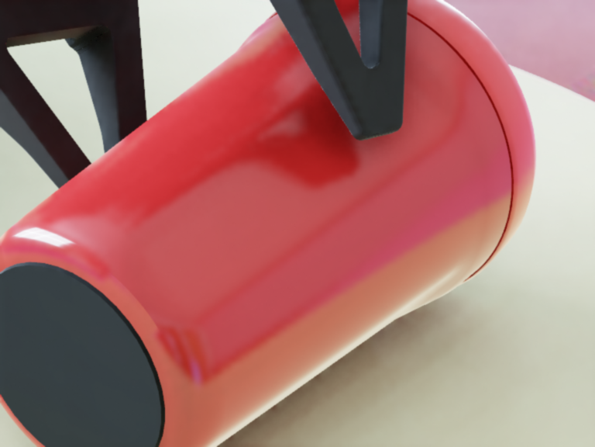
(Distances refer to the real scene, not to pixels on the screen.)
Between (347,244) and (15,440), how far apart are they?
9.3cm

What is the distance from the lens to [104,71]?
1.595 ft

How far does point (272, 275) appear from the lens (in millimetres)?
386

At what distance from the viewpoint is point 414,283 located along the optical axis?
1.404ft

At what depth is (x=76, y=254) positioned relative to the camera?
0.371 metres

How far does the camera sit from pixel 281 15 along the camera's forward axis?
394 mm

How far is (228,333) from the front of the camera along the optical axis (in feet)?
1.232

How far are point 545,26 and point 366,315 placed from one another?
20.12 inches

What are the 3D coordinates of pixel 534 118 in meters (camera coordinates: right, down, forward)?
(0.083, -0.037, 0.629)

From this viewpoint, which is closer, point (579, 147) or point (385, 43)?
point (385, 43)

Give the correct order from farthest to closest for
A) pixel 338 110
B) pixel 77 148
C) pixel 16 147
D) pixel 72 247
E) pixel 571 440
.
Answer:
pixel 16 147, pixel 77 148, pixel 571 440, pixel 338 110, pixel 72 247

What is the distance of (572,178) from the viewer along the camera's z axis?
580 millimetres

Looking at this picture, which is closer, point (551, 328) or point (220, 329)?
point (220, 329)

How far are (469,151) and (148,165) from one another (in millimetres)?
87

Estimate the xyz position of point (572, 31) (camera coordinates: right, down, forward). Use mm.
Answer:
(138, -96, 899)

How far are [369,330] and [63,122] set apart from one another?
22.2cm

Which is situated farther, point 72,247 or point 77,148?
point 77,148

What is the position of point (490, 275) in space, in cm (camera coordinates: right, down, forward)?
(5.5, 1.5, 51.1)

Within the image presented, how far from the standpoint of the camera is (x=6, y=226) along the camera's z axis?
20.98 inches

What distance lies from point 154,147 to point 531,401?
0.390 ft

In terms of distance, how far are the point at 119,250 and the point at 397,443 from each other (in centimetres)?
9.5

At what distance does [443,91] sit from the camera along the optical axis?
0.435 meters

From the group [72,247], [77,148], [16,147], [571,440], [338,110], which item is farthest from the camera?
[16,147]
